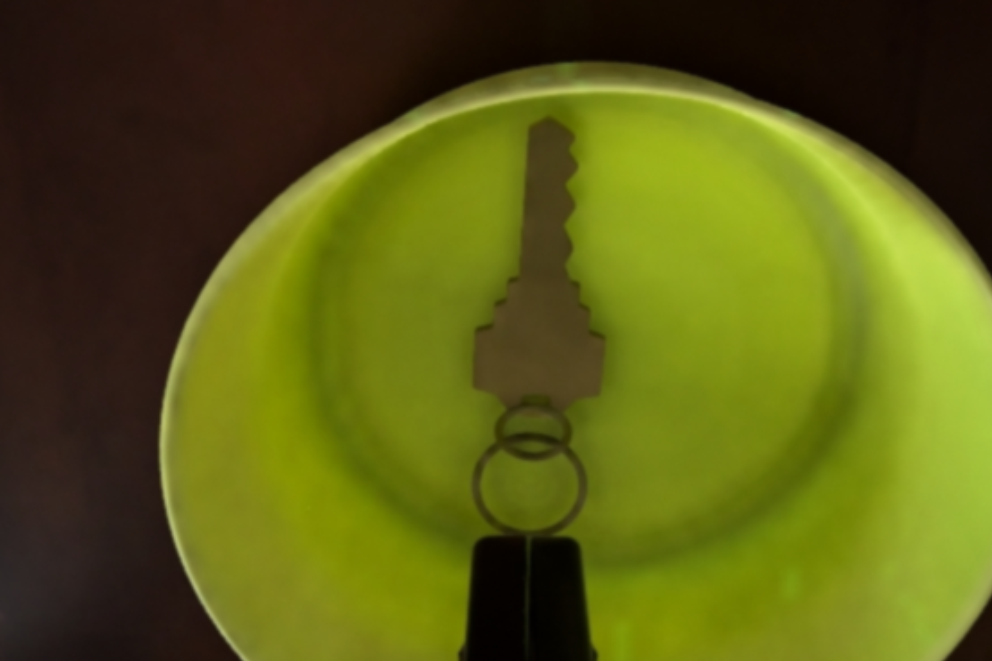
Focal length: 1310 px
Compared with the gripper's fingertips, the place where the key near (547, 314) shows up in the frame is higher.
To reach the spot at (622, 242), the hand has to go right.
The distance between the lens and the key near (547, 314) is 21.6 centimetres.
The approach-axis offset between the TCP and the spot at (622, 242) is 5.5 centimetres.
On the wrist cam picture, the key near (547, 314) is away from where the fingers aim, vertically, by 1.6 centimetres up.
